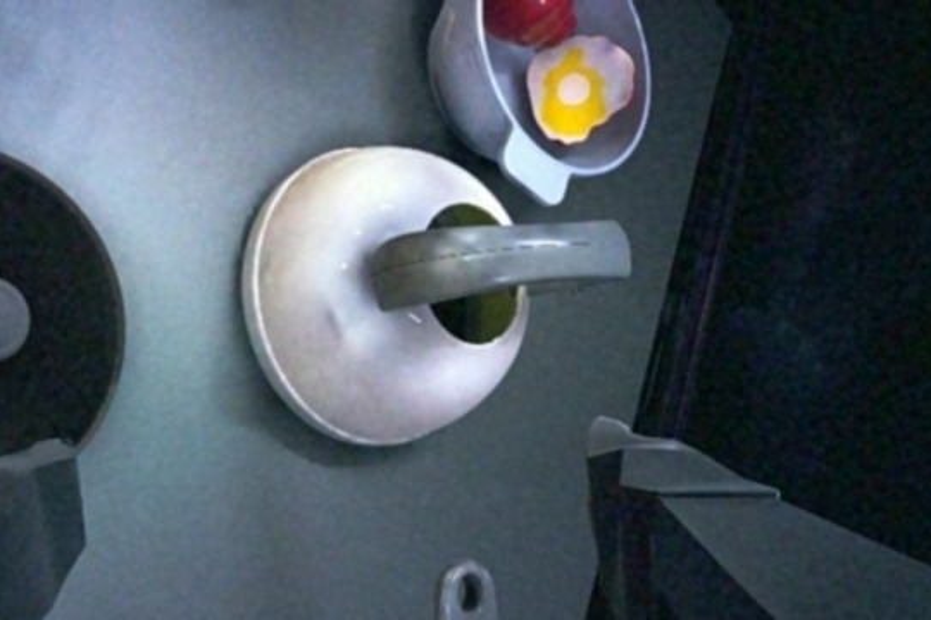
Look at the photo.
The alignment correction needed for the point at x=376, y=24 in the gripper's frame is 1 centimeter to the left and 5 centimeters down.
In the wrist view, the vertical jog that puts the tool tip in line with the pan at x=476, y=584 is 14 centimeters down.
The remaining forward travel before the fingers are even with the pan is 12 centimeters.
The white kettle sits 40 centimeters from the camera.
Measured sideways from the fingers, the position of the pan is 3 centimeters to the right.
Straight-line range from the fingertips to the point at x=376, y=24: 40 centimeters.
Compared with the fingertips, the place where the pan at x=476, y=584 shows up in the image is lower.
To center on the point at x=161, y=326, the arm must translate left.
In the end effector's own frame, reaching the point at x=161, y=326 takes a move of 8 centimeters to the left, 13 centimeters down and 25 centimeters forward.
